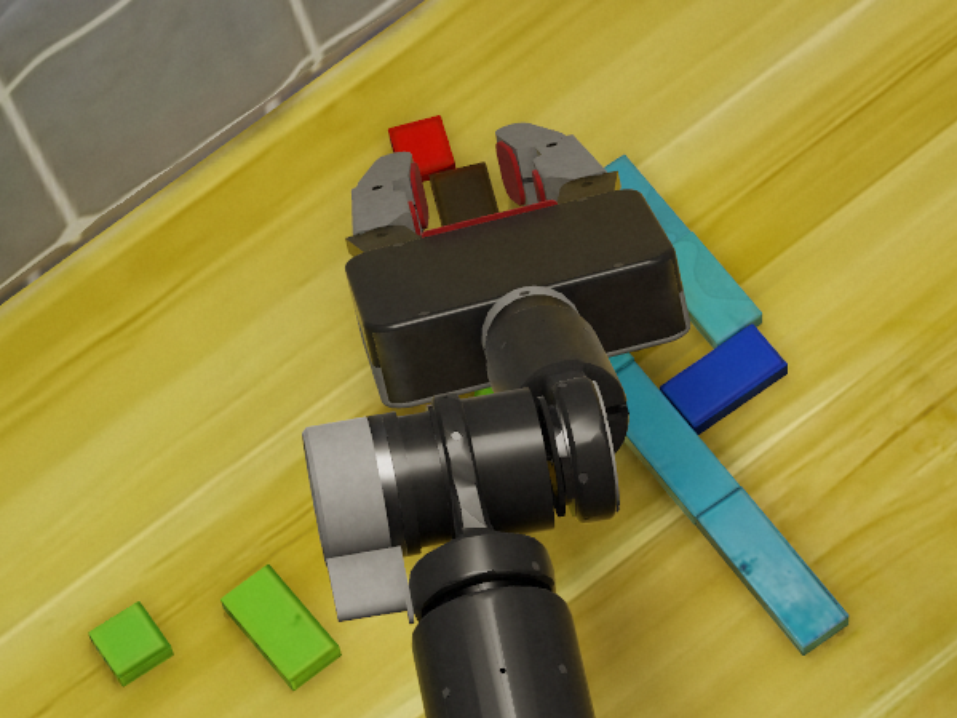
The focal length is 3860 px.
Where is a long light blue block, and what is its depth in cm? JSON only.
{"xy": [753, 562], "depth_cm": 189.0}
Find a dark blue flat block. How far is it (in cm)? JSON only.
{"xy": [740, 374], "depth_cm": 193.4}
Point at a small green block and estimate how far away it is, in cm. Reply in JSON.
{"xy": [141, 643], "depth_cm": 188.3}
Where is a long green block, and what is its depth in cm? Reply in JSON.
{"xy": [309, 646], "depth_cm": 187.9}
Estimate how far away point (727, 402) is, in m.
1.928
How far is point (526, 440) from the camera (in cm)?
155.6
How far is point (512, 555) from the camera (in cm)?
153.4
